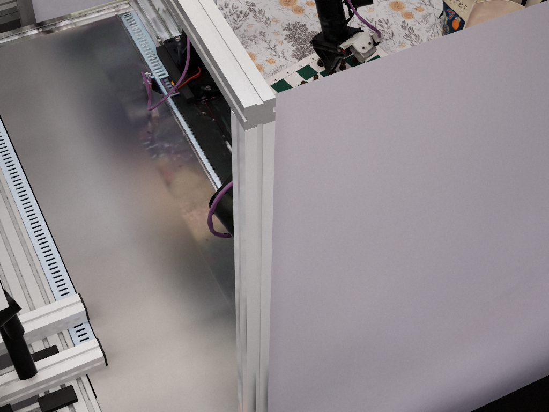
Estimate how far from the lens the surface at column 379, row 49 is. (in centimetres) About 236 cm
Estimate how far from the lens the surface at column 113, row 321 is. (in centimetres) About 189 cm
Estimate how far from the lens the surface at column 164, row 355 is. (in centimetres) About 185 cm
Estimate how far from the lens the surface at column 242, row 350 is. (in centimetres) About 132 cm
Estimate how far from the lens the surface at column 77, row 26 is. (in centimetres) About 239 cm
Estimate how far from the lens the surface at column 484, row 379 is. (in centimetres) About 182 cm
